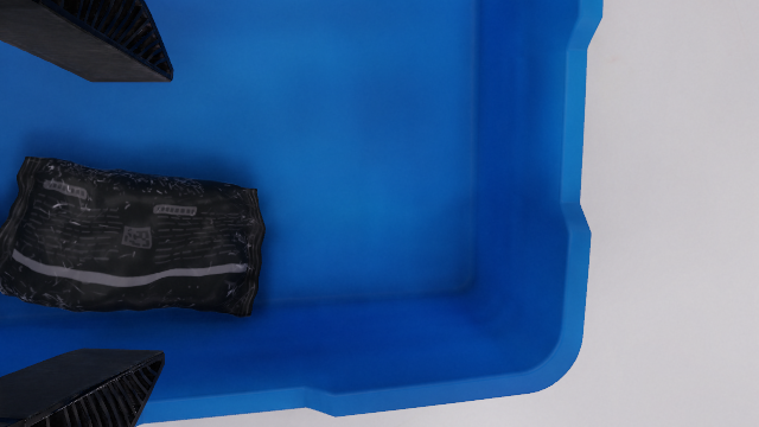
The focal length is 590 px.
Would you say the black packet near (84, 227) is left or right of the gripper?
left
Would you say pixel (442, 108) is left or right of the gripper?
right
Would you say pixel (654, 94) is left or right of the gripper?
right
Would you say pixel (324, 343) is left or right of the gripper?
right
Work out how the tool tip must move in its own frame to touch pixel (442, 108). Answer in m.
0.097 to the right, 0.060 up, 0.133 forward
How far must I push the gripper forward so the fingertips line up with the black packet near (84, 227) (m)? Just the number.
0.073
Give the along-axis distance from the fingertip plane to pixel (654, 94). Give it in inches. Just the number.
6.6
